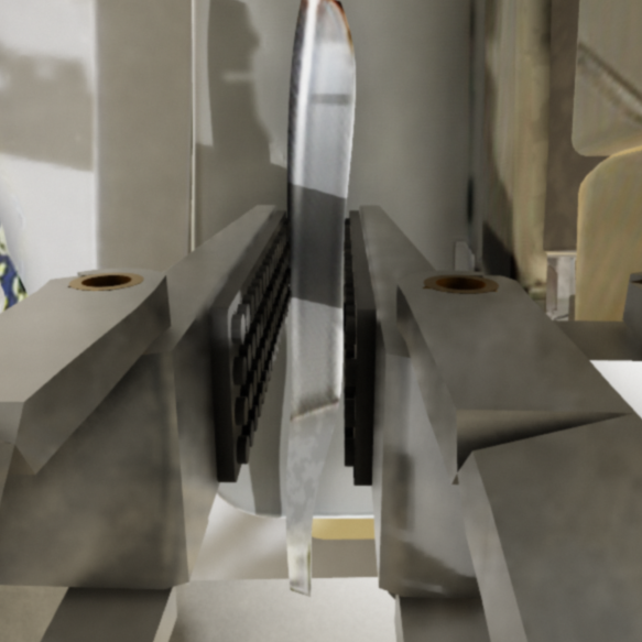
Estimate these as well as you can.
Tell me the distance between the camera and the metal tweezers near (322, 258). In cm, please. 13.2 cm
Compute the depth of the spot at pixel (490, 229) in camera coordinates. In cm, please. 14.4 cm
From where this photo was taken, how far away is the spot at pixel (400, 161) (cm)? 16.5 cm
